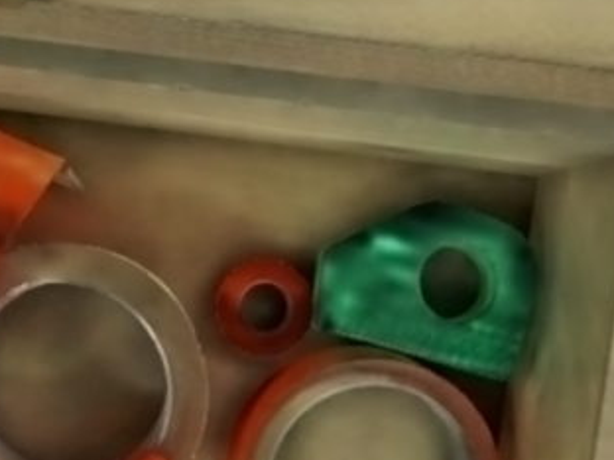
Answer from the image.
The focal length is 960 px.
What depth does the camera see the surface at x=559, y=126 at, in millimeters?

The depth is 277 millimeters.

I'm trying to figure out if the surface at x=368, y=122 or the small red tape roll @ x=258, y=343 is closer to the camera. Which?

The surface at x=368, y=122, I think.

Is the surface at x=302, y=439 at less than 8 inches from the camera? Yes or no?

no

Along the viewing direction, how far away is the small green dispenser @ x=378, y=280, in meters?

Somewhere near 0.324 meters.

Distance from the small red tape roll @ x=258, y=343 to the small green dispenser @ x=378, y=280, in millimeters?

roughly 46 millimeters

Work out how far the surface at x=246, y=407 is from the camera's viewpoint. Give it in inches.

Roughly 13.3 inches from the viewpoint.

